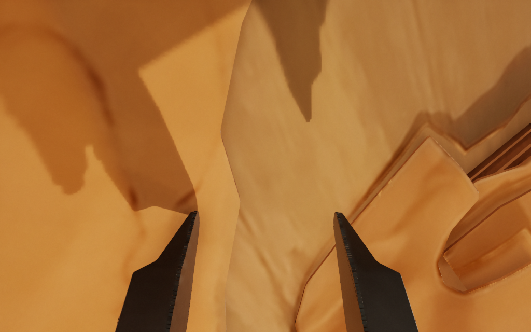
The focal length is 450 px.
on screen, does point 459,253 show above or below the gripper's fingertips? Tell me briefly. Point 459,253 appears below the gripper's fingertips in the image.
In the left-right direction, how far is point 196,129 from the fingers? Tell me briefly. Should be 2.3 centimetres to the left.
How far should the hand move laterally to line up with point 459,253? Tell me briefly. From here, 9.0 centimetres to the right.
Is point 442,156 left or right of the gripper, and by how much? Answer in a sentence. It comes to 7.8 centimetres to the right.
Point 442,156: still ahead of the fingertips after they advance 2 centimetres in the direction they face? Yes.
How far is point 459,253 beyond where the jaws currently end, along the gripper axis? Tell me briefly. 3.0 centimetres.
